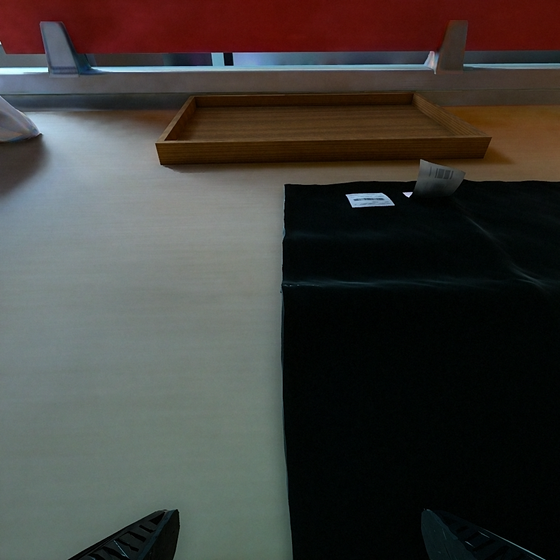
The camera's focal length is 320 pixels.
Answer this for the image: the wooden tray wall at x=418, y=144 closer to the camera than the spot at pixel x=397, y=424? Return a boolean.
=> false
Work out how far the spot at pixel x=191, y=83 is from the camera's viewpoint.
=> From where the picture was taken, the spot at pixel x=191, y=83 is about 22.0 inches away.
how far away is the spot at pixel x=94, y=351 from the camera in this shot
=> The spot at pixel x=94, y=351 sits 7.0 inches from the camera.
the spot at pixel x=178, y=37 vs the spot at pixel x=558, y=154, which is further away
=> In this photo, of the spot at pixel x=178, y=37 and the spot at pixel x=558, y=154, the more distant one is the spot at pixel x=178, y=37.
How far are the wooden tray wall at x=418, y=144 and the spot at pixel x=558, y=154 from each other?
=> The 3D distance between the wooden tray wall at x=418, y=144 and the spot at pixel x=558, y=154 comes to 7.4 inches.
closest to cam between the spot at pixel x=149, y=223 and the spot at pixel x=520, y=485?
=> Between the spot at pixel x=520, y=485 and the spot at pixel x=149, y=223, the nearer to the camera turns out to be the spot at pixel x=520, y=485.
